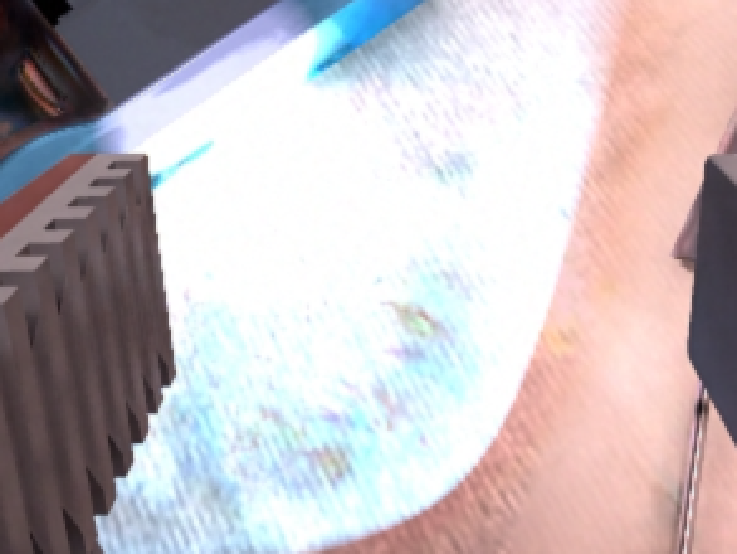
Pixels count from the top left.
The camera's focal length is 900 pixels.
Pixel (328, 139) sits 211 mm from the camera.
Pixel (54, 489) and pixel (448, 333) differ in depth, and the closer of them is pixel (54, 489).
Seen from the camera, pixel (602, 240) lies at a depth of 198 mm.
